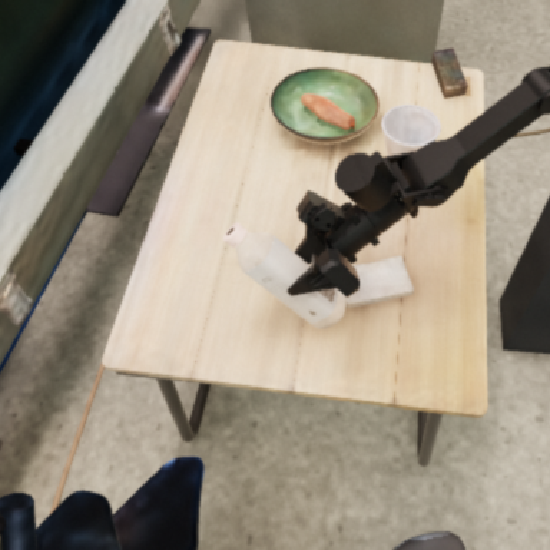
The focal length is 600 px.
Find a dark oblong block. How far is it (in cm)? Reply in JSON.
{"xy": [449, 85], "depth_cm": 124.9}
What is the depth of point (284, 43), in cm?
174.7
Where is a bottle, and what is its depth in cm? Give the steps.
Location: (269, 272)
Edges: (242, 240), (340, 319)
Size in the image = sqrt((340 - 242)^2 + (319 - 240)^2) = 126 px
Actual size: about 18.9 cm
Depth = focal length * actual size / size in the image = 600 * 18.9 / 126 = 90.0 cm
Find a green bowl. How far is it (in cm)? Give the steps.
Location: (340, 90)
Edges: (271, 105), (379, 105)
Size in the image = 379 - 271 = 108 px
Actual size: about 21.2 cm
Depth = focal length * actual size / size in the image = 600 * 21.2 / 108 = 117.8 cm
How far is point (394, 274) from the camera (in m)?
0.996
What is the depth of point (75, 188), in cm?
118.8
